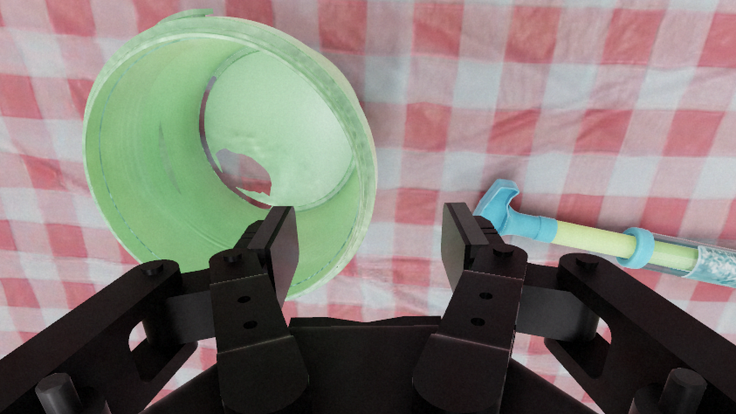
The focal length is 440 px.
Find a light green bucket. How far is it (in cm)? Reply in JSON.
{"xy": [286, 84], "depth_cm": 30.0}
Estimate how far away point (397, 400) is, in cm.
6.8
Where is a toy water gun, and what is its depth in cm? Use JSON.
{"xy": [725, 268], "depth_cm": 31.4}
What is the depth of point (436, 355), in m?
0.06
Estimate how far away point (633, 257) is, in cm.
31.5
